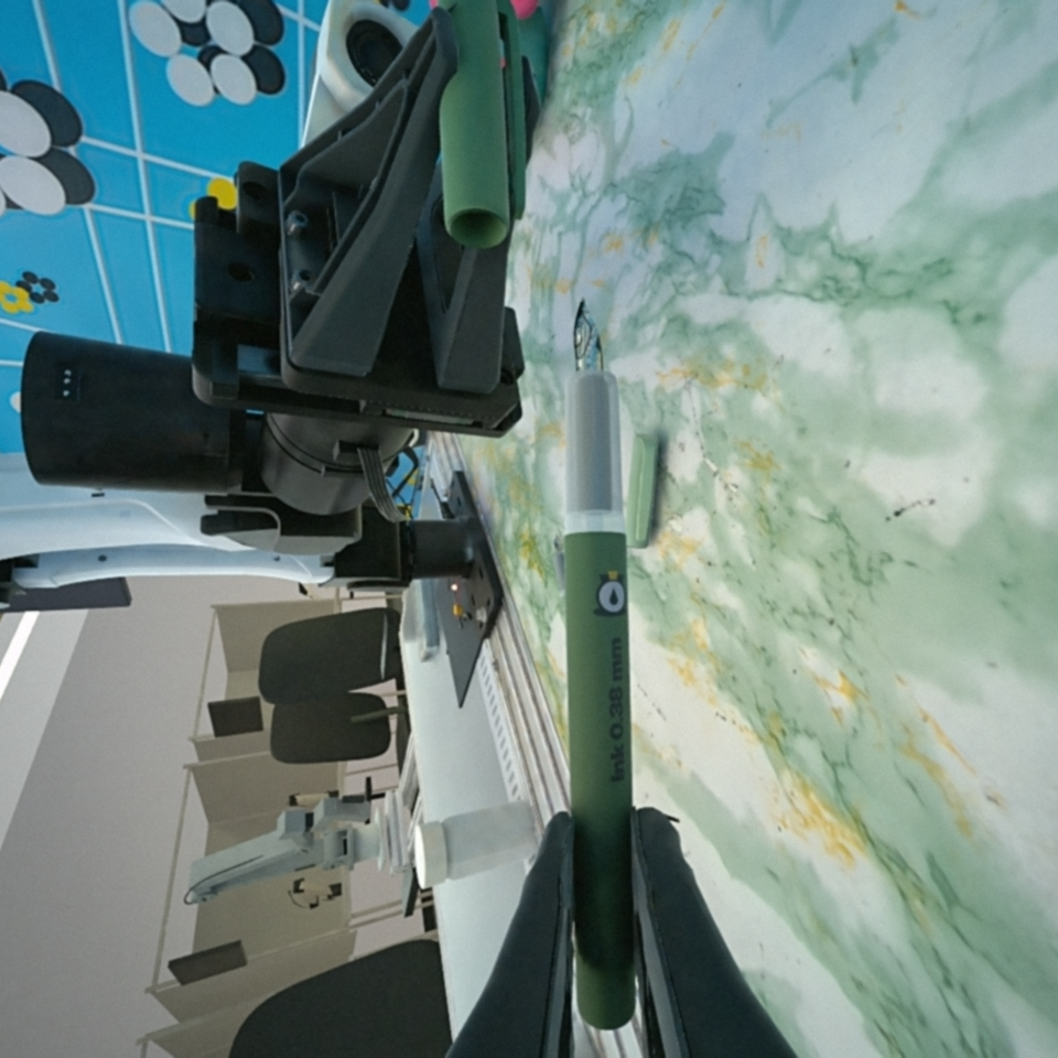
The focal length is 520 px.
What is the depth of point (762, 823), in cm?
20.6
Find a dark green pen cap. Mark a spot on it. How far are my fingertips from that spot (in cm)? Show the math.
Where the fingertips would meet: pixel (605, 845), depth ~ 9.0 cm
Dark green pen cap: pixel (464, 95), depth ~ 10.3 cm
Ahead = object depth - fingertip depth = 10.3 - 9.0 = 1.3 cm
Right of the fingertips ~ -2.7 cm
Down from the fingertips ~ -14.0 cm
Straight-line distance = sqrt(ahead**2 + right**2 + down**2) = sqrt(1.3**2 + (-2.7)**2 + (-14.0)**2) = 14.3 cm
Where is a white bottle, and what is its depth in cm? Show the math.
Position in the image: (463, 835)
Edge pixels: (446, 849), (534, 827)
Size in the image = sqrt((534 - 446)**2 + (849 - 827)**2) = 91 px
Real size ~ 6.8 cm
Distance from the camera = focal length * real size / size in the image = 520 * 6.8 / 91 = 38.9 cm
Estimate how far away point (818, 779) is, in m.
0.183
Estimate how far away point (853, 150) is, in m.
0.171
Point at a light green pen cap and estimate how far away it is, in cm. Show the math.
Position in the image: (634, 529)
Edge pixels: (636, 548), (646, 434)
Size in the image = sqrt((646 - 636)**2 + (548 - 434)**2) = 114 px
Real size ~ 5.8 cm
Distance from the camera = focal length * real size / size in the image = 520 * 5.8 / 114 = 26.5 cm
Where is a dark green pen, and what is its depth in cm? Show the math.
Position in the image: (608, 910)
Edge pixels: (589, 315), (606, 1030)
Size in the image = sqrt((606 - 589)**2 + (1030 - 315)**2) = 715 px
Real size ~ 12.1 cm
Distance from the camera = focal length * real size / size in the image = 520 * 12.1 / 715 = 8.8 cm
